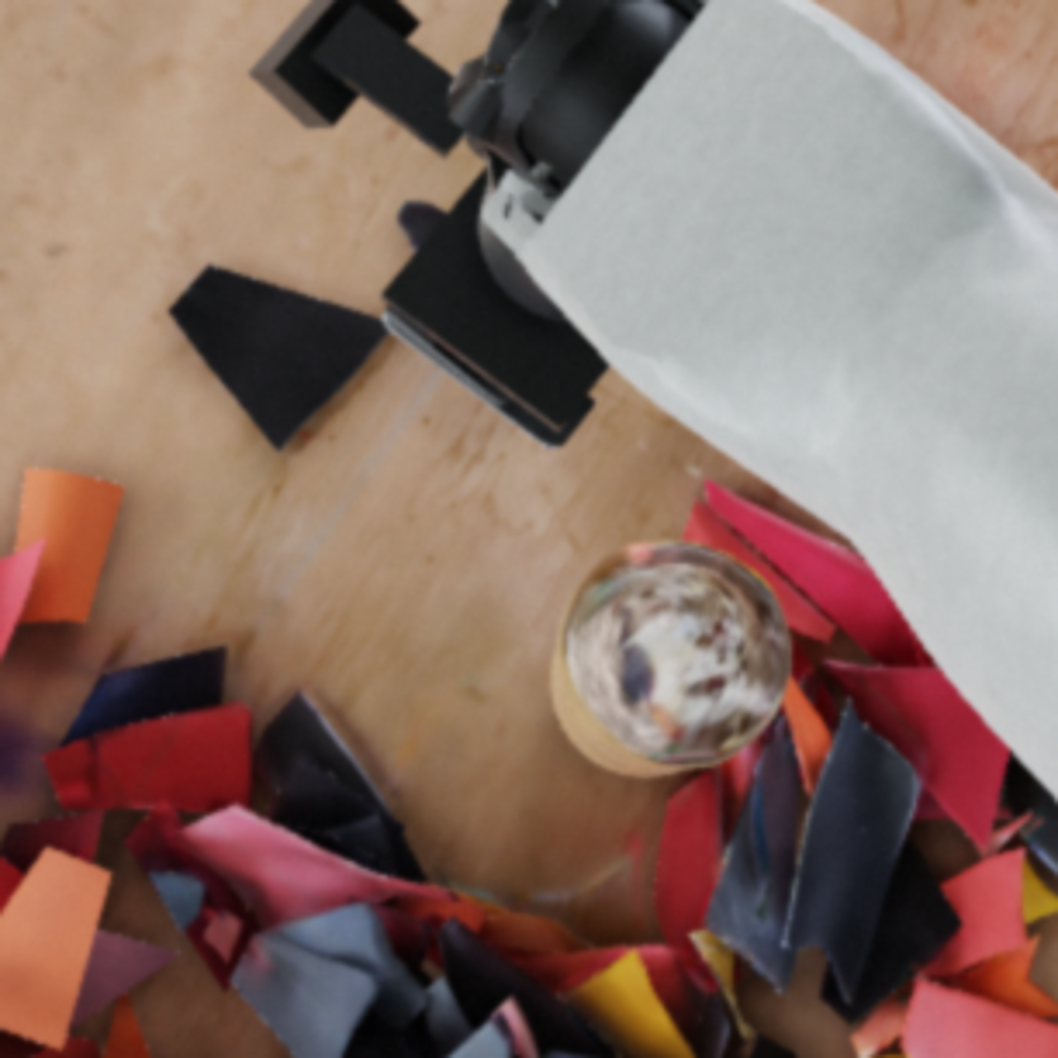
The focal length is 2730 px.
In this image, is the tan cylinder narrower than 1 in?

no

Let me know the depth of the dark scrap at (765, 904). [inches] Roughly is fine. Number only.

34

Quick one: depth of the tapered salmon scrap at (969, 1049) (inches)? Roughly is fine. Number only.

35

